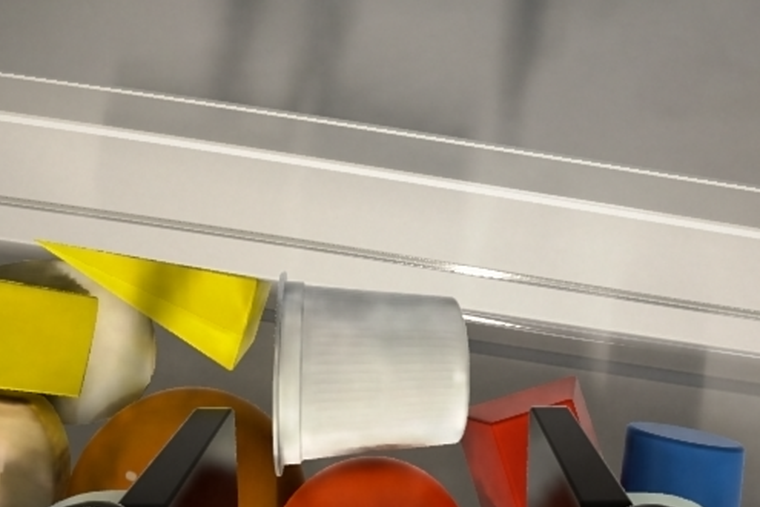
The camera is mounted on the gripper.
In this picture, how far from the camera is the yellow rectangular block at (5,351)?
Options: 6.9 inches | 3.6 inches

6.9 inches

distance left right from fingers to the yellow wedge block at (183,300)?
Options: 2.0 inches right | 2.0 inches left

2.0 inches left

how much to nudge the hand left or right for the yellow rectangular block at (5,351)
Options: 4.2 inches right | 4.2 inches left

4.2 inches left

